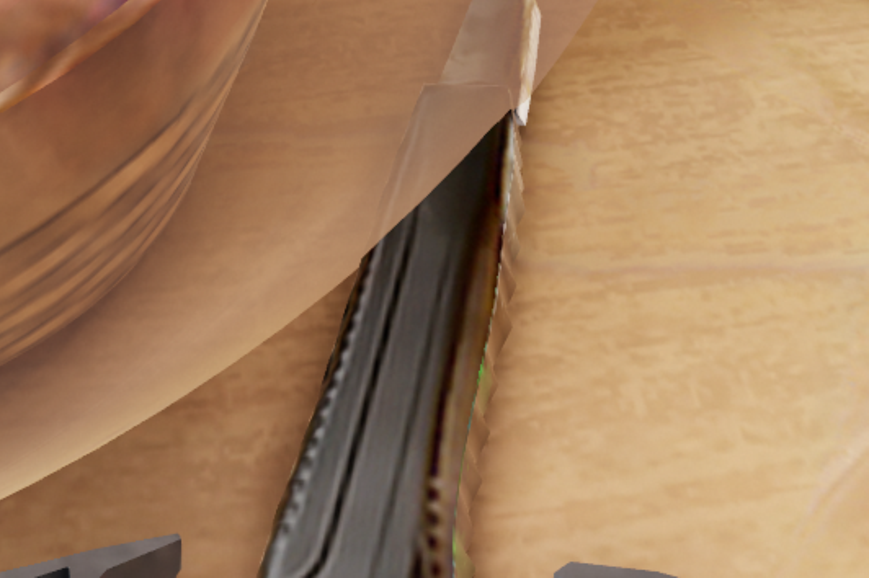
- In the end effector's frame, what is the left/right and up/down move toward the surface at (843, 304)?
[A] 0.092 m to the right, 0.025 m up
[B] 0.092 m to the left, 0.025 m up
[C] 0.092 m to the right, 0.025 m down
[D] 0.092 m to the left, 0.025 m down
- [A] 0.092 m to the right, 0.025 m up
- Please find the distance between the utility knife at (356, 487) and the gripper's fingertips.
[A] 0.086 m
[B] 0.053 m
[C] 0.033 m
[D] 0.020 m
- [C] 0.033 m
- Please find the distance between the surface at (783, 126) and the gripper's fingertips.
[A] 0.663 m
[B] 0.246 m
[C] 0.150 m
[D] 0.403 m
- [C] 0.150 m
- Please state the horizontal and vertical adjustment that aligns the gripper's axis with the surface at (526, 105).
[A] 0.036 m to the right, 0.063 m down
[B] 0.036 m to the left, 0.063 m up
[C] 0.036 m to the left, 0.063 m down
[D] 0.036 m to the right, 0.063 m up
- [D] 0.036 m to the right, 0.063 m up
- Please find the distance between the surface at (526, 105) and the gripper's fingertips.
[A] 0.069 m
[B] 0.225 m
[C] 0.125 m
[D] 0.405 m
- [C] 0.125 m
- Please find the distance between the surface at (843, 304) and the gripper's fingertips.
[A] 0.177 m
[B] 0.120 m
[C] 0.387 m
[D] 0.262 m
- [B] 0.120 m
